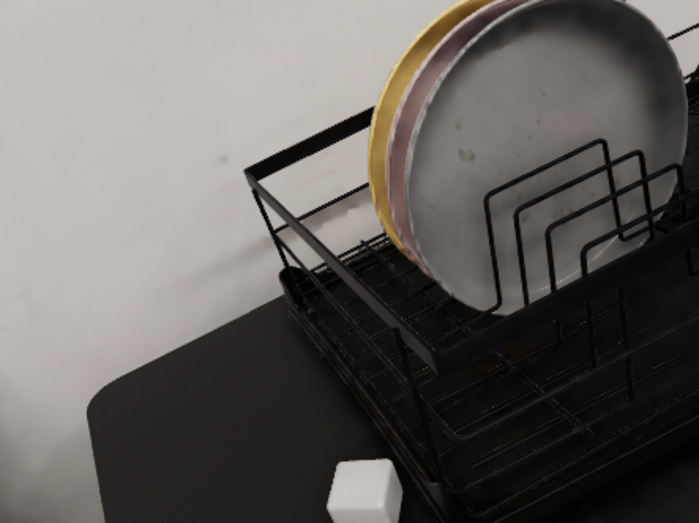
- How far back from the lens is the white cube @ 354,487? Reply in plain English.
- It's 15.1 in away.
- Depth order question: does the spot at pixel 464,156 come after the spot at pixel 130,394 going away from the camera? Write 1 for yes and 0 for no.
- 0
- How far is the spot at pixel 136,222 from where the picture was taken? Reply in plain English.
- 24.4 in, roughly.
- the spot at pixel 5,333 or the spot at pixel 415,103 nearer to camera
Reply in plain English.
- The spot at pixel 415,103 is nearer the lens.
- Which is the closer of the two, the spot at pixel 475,148 or the spot at pixel 40,301? Reply in plain English.
- The spot at pixel 475,148, it seems.
